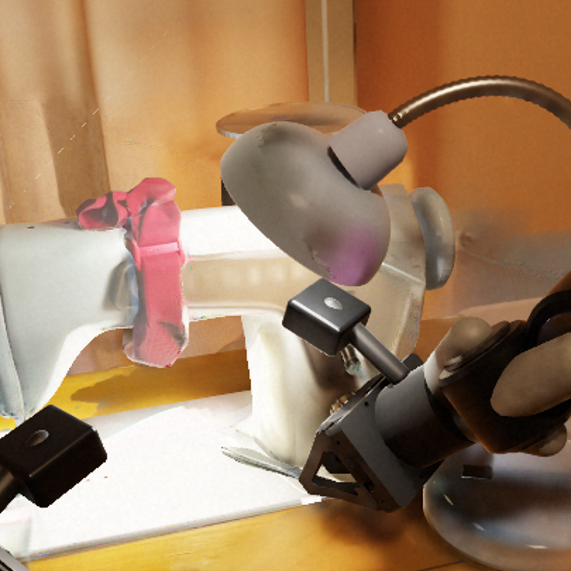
Who's closer to the camera, the surface at [151, 363] or the surface at [547, 296]?

the surface at [547, 296]

Distance, the metal tweezers at [264, 463] to the round shallow dish at [333, 119]? No need to be exact. Write numbers in words.

twenty-seven centimetres

What depth would a depth sensor at the camera report for the surface at [298, 423]? No need to be exact. Write numbers in words.

sixty-two centimetres

Depth of the surface at [496, 526] from the viewer? No need to be exact. Write numbers in words.

fifty-two centimetres

How much distance separates the camera from the round shallow dish at [333, 119]? No need to be exact. Write numbers in words.

sixty-five centimetres

Not the pixel distance, the real one: how far is the surface at [248, 396] from the surface at [151, 363]? No need to be exact. Write numbers in words.

eighteen centimetres

For this photo, is the surface at [233, 129] or the surface at [248, 396] closer to the camera?

the surface at [233, 129]

